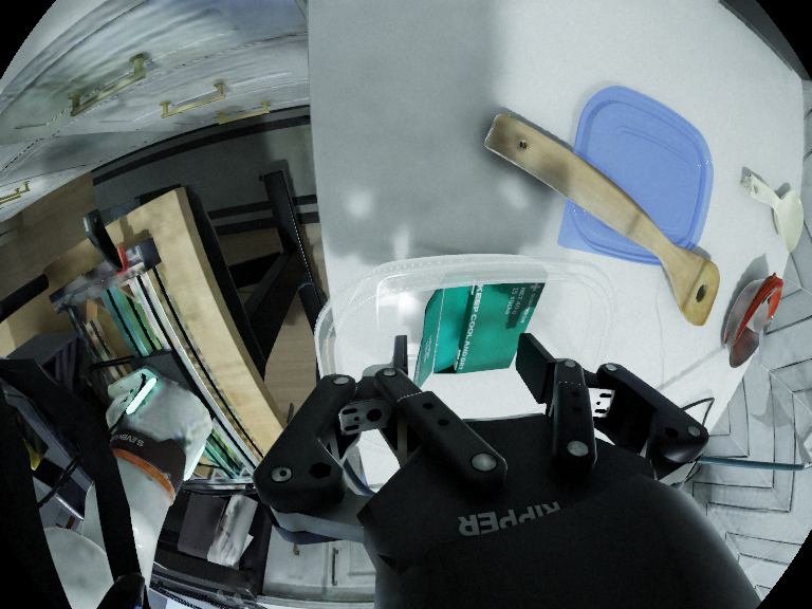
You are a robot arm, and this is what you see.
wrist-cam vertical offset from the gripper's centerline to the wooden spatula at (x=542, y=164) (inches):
up 3.9
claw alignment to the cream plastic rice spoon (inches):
right 12.0 / up 5.3
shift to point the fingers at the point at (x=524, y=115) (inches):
right 1.6 / up 5.1
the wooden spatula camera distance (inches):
6.1
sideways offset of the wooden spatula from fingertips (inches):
right 1.8
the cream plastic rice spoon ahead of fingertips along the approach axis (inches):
1.6
